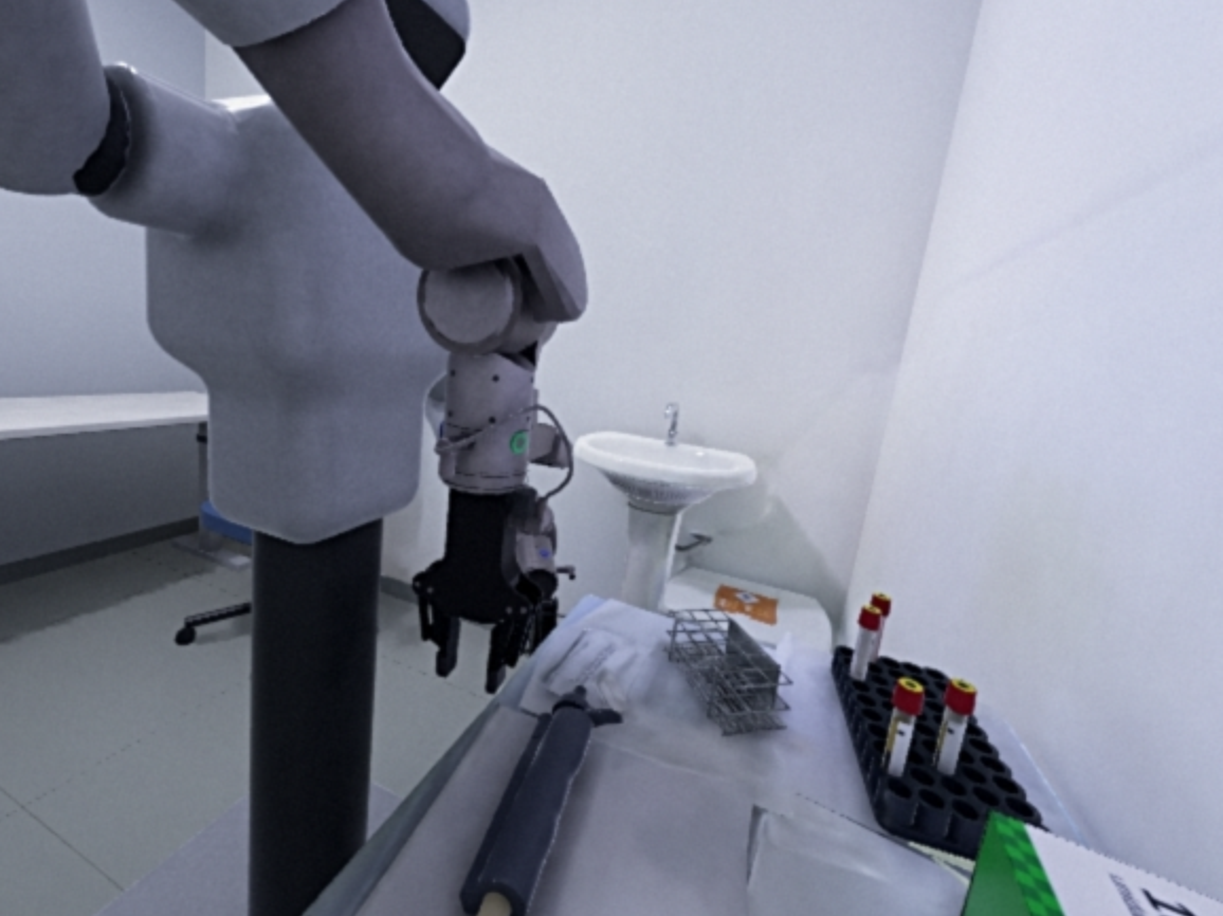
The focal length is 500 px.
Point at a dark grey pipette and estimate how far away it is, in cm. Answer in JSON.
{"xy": [559, 735], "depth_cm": 32.9}
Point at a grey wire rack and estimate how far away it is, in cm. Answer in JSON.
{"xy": [760, 680], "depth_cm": 42.9}
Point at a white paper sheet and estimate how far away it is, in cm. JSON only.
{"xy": [699, 743], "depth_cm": 37.0}
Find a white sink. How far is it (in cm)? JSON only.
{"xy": [633, 466], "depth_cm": 118.4}
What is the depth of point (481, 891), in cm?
23.9
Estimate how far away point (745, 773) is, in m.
0.348
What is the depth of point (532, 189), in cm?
27.0
